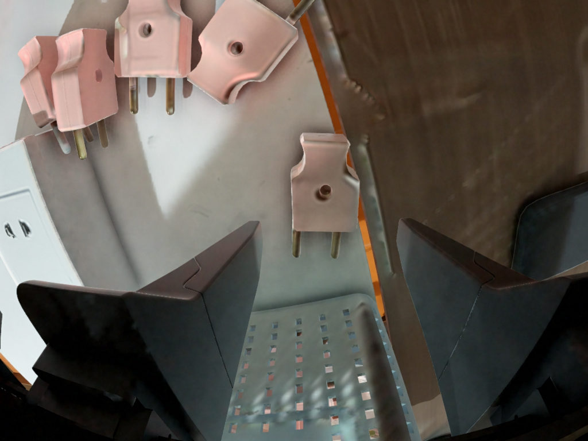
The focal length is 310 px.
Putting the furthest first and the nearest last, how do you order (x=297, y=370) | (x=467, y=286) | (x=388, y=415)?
(x=297, y=370)
(x=388, y=415)
(x=467, y=286)

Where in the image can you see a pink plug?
[313,189]

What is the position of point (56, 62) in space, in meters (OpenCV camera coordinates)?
(-0.108, -0.072, 0.096)

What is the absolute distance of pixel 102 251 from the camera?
0.143 metres

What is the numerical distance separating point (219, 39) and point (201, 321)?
0.099m

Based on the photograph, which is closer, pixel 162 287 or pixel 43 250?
pixel 162 287

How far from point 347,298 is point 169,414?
13.1 cm

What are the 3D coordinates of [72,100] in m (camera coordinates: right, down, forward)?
(-0.088, -0.048, 0.093)

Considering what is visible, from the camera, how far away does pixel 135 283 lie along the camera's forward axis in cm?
17.1

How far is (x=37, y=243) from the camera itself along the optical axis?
11.3 centimetres

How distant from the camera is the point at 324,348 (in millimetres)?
138

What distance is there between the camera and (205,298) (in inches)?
2.39

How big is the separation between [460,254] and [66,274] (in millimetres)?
164

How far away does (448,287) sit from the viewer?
0.070 meters

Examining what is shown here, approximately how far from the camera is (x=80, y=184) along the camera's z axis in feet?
0.420

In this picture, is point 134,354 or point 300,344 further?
point 300,344

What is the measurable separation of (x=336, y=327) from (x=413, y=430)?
69 millimetres

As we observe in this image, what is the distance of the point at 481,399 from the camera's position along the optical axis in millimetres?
52
